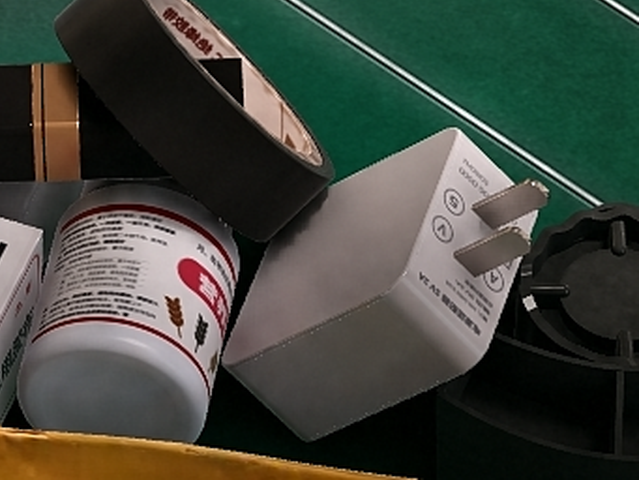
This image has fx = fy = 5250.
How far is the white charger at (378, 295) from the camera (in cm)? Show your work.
Actual span ≈ 6.3 cm
Edges: (271, 410), (498, 168)
Span in the image = √((498 - 271)² + (410 - 168)²) = 332 px
Distance from the camera = focal length × actual span / span in the image = 5250 × 6.3 / 332 = 99.6 cm
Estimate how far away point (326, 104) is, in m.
1.064
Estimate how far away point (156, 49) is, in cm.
98.5
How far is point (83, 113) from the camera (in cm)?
99.3
